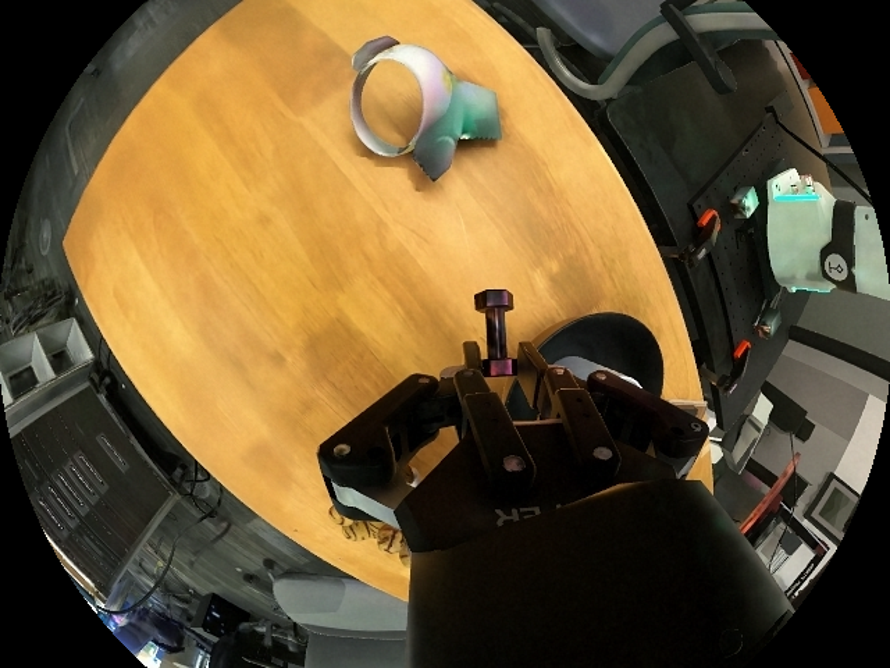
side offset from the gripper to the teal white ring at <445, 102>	28 millimeters to the left
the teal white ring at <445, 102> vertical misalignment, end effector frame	173 millimeters up
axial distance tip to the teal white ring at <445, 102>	85 millimeters
